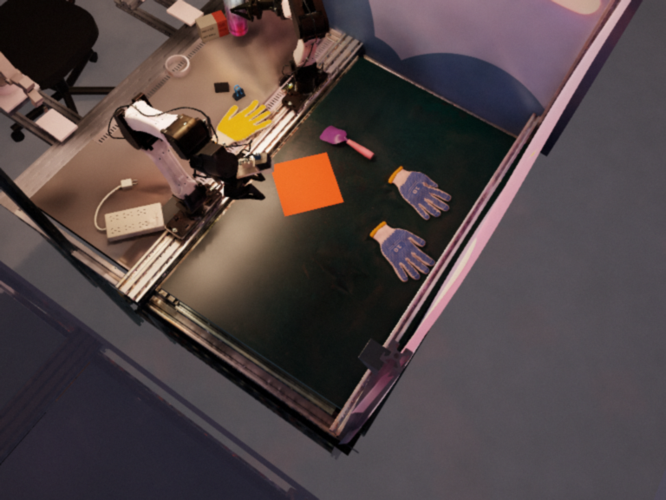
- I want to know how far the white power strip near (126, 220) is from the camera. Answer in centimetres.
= 171
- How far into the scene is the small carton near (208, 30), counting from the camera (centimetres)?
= 201
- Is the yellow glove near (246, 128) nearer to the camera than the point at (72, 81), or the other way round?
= yellow glove near (246, 128)
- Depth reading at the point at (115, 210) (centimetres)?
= 175
